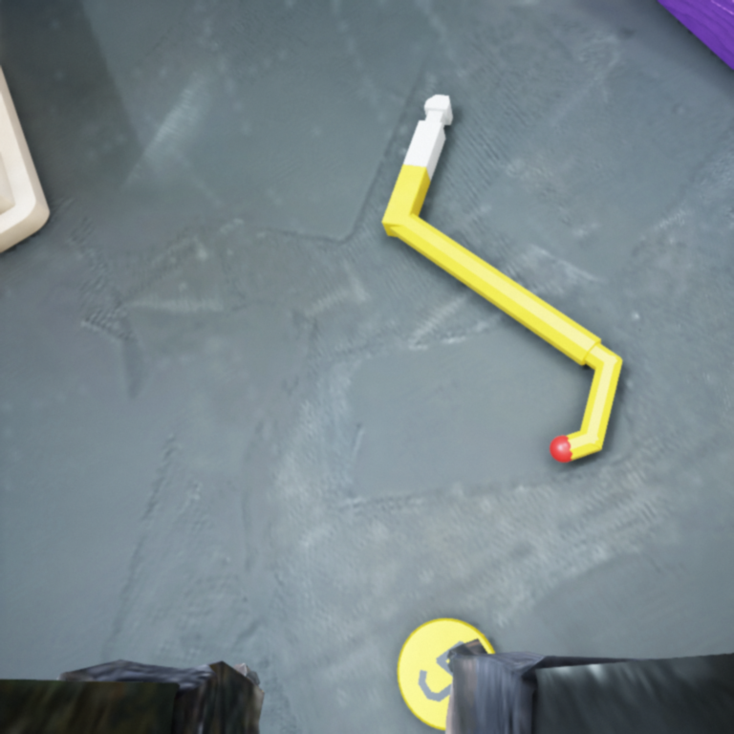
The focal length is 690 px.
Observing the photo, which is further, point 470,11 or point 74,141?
point 74,141

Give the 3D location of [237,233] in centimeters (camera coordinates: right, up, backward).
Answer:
(-4.5, 4.6, -23.7)

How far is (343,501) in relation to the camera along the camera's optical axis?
0.193m

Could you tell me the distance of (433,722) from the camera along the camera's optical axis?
163 mm

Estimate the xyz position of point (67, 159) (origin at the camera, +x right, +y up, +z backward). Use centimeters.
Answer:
(-11.9, 8.3, -27.3)

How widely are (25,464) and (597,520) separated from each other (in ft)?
0.584

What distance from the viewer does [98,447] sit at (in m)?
0.220

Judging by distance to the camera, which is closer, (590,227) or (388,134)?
(590,227)

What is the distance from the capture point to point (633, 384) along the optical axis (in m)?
0.184

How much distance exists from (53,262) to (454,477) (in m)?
0.170

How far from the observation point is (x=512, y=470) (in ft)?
0.603

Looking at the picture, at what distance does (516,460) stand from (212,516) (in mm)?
89

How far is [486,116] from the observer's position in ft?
0.749

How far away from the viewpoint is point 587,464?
0.589 feet

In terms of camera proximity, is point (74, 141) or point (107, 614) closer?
point (107, 614)

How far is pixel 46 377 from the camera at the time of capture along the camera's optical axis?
236mm

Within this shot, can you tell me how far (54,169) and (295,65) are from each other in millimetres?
104

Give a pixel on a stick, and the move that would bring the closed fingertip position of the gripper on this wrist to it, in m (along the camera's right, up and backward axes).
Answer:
(602, 358), offset (0.063, 0.045, -0.092)
